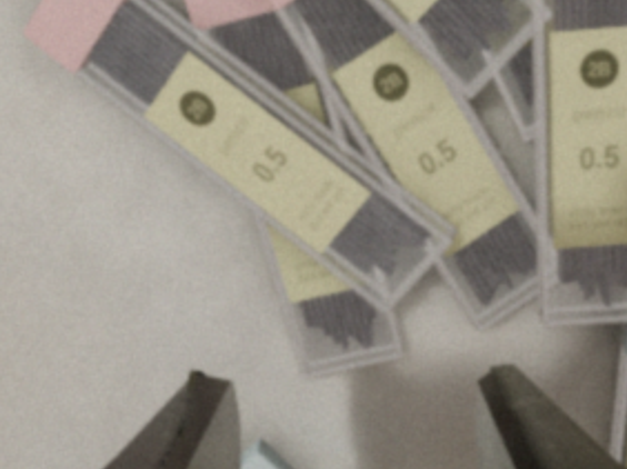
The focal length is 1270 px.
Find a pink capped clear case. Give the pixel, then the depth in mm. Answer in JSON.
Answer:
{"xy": [363, 238], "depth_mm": 198}

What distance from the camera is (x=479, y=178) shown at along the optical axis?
0.201 meters

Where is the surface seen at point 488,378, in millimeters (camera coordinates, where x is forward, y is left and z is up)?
(143, -19, -16)

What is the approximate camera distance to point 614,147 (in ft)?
0.625

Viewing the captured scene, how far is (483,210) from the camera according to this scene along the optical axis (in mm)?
202

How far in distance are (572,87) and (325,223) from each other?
1.70 inches

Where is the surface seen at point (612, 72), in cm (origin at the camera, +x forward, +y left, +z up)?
(18.5, -4.4, 2.4)

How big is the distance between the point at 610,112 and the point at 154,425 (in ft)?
0.303

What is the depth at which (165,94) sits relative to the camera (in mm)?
196

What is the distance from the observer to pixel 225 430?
0.141m

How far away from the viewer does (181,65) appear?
0.634 ft

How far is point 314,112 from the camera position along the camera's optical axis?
0.657 feet

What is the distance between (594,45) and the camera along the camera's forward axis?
0.601 ft

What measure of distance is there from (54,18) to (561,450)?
116 mm

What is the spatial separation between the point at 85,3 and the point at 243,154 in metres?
0.034
